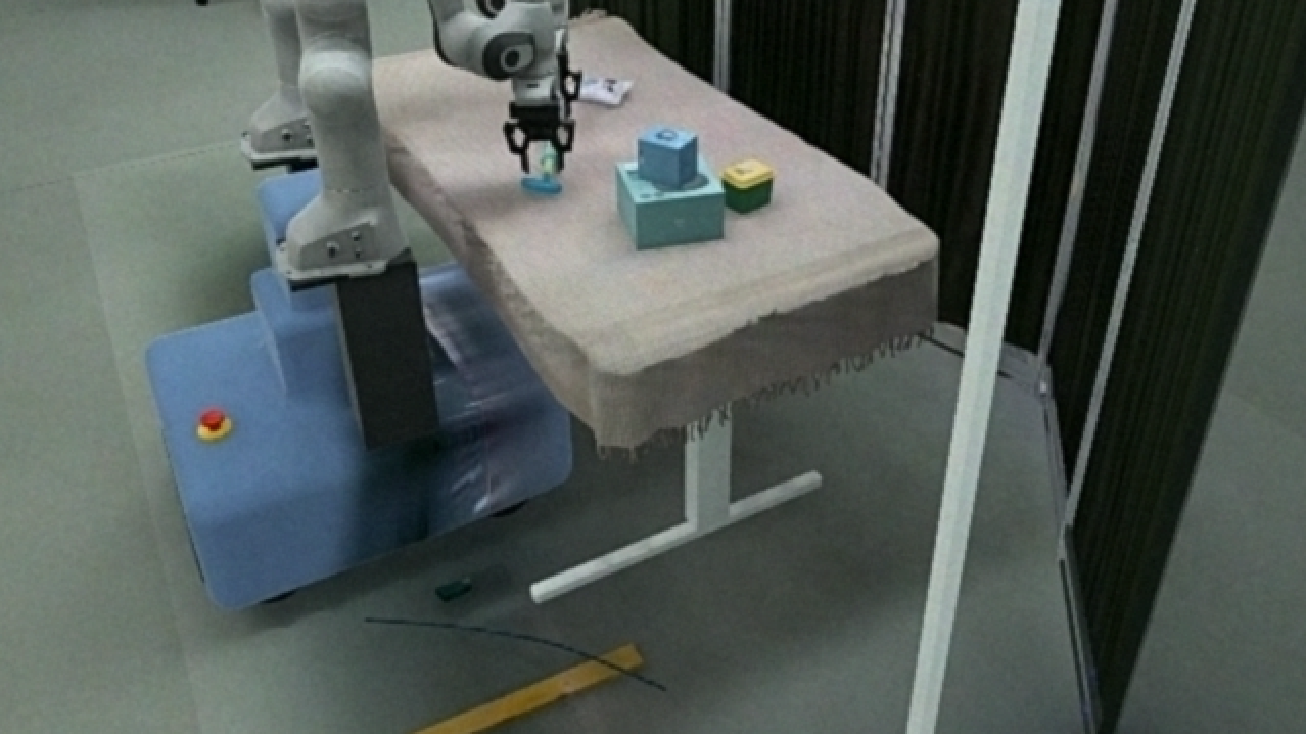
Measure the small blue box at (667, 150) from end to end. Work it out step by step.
Physical size: about 10.8 cm
Edges: (667, 126), (667, 186)
Size in pixels = 186 - 126 = 60 px
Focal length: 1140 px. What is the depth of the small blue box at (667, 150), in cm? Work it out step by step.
Distance from the camera = focal length * physical size / size in pixels = 1140 * 10.8 / 60 = 205.2 cm
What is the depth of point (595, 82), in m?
2.588
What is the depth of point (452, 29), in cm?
201.0
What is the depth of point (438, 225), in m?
2.366
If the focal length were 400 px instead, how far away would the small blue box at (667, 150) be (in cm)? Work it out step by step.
Distance from the camera = focal length * physical size / size in pixels = 400 * 10.8 / 60 = 72.0 cm
